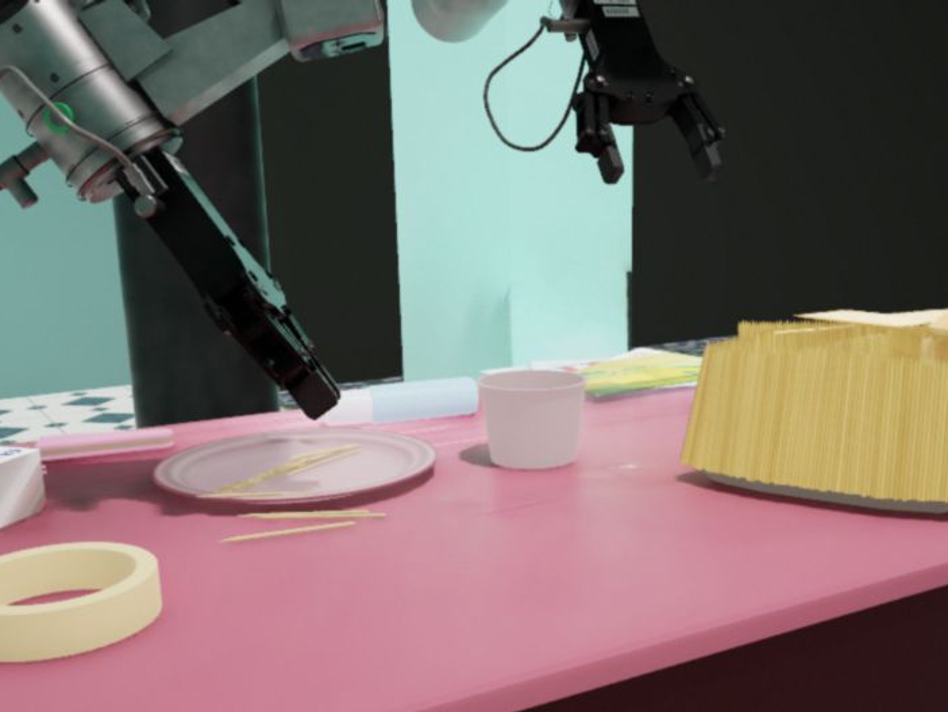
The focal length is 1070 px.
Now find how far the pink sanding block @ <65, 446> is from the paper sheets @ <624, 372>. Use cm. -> 43.0 centimeters
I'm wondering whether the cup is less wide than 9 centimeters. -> yes
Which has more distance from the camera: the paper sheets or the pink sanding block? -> the paper sheets
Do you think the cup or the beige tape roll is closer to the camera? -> the beige tape roll
